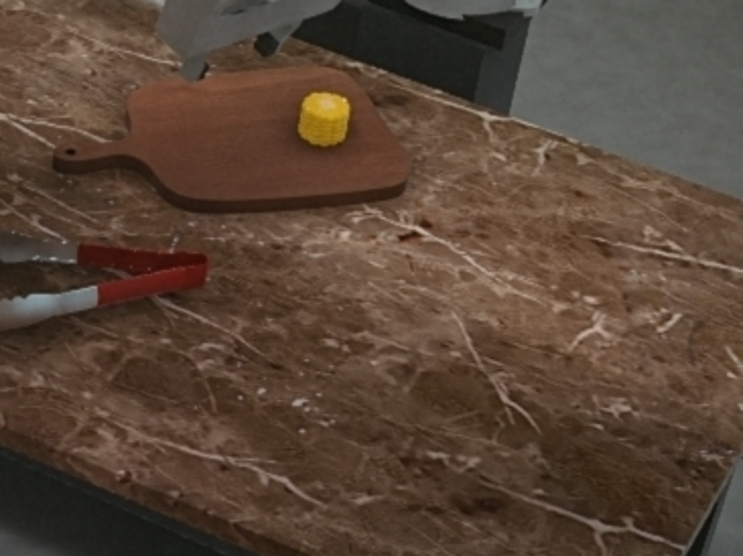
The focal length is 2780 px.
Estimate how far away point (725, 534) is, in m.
3.458
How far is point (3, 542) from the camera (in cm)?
332.1
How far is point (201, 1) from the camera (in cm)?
223.9
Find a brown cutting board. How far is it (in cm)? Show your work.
Pixel: (236, 171)
Endpoints: (52, 160), (391, 129)
Size in the image = √((391 - 52)² + (160 - 129)²) = 340 px
Physical size ≈ 34.0 cm
Distance = focal length × physical size / size in the image = 2780 × 34.0 / 340 = 278.0 cm
